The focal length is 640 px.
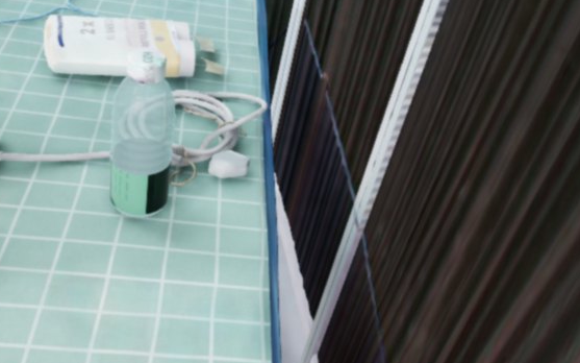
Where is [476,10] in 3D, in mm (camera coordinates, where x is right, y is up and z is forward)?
(191, 174, 655)

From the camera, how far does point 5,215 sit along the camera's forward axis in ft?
1.974

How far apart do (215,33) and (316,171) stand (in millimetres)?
400

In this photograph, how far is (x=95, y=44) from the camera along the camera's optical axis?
2.543ft

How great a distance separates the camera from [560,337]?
0.418 m

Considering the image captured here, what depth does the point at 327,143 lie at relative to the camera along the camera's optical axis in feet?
3.889

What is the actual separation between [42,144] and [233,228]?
0.232m

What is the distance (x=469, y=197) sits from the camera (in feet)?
1.989

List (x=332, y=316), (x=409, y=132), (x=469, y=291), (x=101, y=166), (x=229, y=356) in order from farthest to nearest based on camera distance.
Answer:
1. (x=332, y=316)
2. (x=409, y=132)
3. (x=101, y=166)
4. (x=469, y=291)
5. (x=229, y=356)

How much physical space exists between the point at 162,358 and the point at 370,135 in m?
0.555

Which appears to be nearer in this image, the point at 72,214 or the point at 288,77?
the point at 72,214

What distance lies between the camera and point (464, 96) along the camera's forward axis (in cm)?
65.6

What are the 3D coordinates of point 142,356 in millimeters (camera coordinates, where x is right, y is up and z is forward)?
(-119, -141, 515)

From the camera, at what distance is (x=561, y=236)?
0.435m

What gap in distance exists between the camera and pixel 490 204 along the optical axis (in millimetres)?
557

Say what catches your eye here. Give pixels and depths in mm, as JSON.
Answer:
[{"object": "clear plastic bottle", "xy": [144, 162], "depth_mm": 584}, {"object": "power strip cable", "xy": [102, 155], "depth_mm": 682}]

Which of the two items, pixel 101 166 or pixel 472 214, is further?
pixel 101 166

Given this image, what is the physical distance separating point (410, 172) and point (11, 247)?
46.3cm
